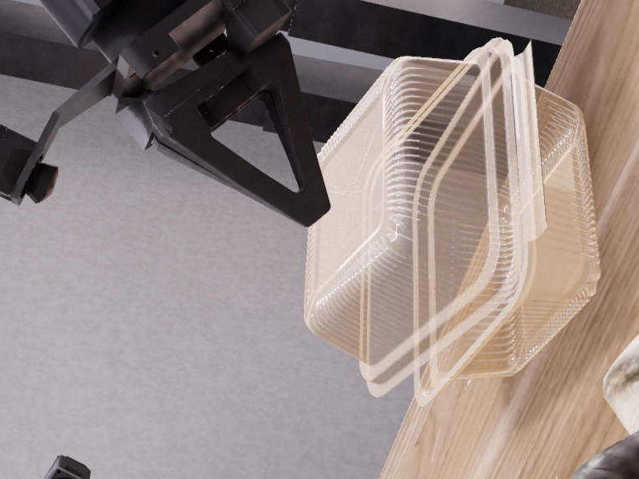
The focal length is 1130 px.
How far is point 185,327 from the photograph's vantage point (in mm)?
2151

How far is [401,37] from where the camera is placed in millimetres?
982

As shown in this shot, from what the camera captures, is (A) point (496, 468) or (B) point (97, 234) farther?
(B) point (97, 234)

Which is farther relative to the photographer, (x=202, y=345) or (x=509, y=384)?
(x=202, y=345)

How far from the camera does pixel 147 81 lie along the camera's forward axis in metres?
0.504

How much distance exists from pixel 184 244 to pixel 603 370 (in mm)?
1977

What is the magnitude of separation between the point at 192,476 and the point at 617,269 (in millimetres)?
1477

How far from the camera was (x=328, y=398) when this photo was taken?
2.080 meters

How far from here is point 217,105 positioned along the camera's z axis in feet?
1.560

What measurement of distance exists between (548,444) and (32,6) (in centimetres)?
70.6

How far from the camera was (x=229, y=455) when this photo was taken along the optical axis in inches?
74.74

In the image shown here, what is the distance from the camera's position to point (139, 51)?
43.3 cm

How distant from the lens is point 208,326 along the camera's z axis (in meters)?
2.170

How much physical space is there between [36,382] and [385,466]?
1351 millimetres

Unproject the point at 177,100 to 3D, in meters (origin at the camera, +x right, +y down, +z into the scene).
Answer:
(-0.058, -0.057, 0.463)

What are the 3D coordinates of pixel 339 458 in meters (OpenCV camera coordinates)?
(0.035, 0.380, 1.957)

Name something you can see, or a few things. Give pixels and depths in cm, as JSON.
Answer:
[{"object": "clear clamshell container", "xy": [447, 232], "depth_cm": 43.0}]

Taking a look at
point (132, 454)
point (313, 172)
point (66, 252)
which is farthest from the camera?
point (66, 252)
